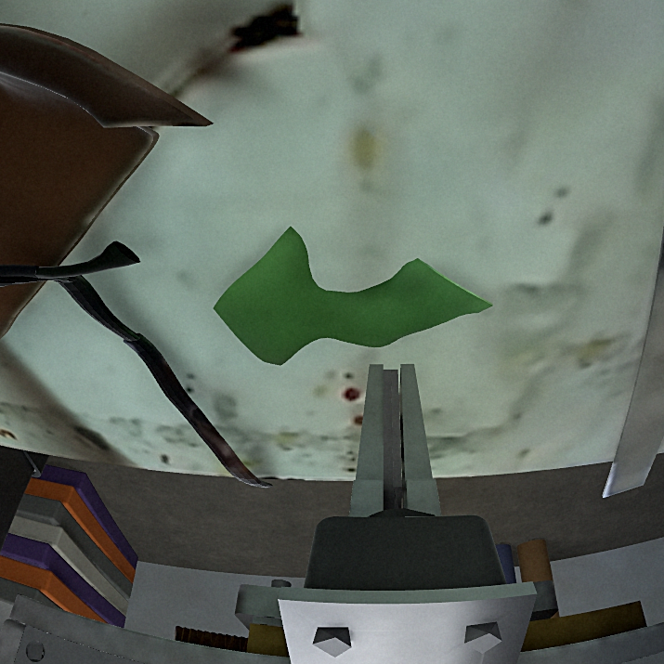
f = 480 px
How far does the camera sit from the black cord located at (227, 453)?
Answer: 21.0 centimetres
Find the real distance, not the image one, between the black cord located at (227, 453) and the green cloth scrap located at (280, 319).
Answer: 7.3 centimetres
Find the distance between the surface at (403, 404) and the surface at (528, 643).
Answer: 7.2 centimetres
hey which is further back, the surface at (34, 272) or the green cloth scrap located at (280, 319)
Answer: the green cloth scrap located at (280, 319)
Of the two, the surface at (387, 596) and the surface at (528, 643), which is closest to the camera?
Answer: the surface at (387, 596)
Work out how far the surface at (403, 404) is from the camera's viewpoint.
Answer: 12.7 centimetres
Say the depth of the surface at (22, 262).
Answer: 14.8 centimetres
